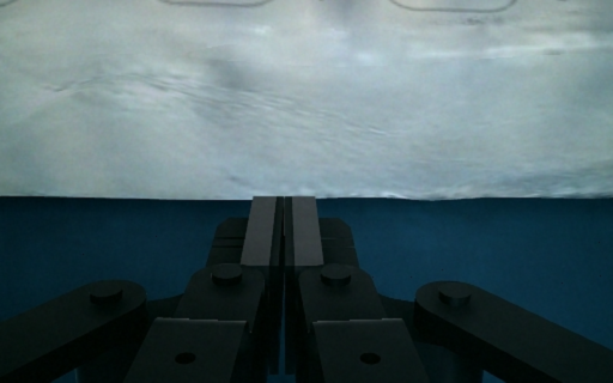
When the surface at x=606, y=214 and the surface at x=243, y=356 are compared by camera distance, the farther is the surface at x=606, y=214.
The range from the camera to the surface at x=35, y=260 is 9 inches.
Checking the surface at x=36, y=123 against the surface at x=352, y=285, the farther from the camera turns out to be the surface at x=36, y=123.
The estimated depth of the surface at x=80, y=29 from the camera is 7 inches.
The distance from the camera to the surface at x=70, y=111 comes out to 8 inches.
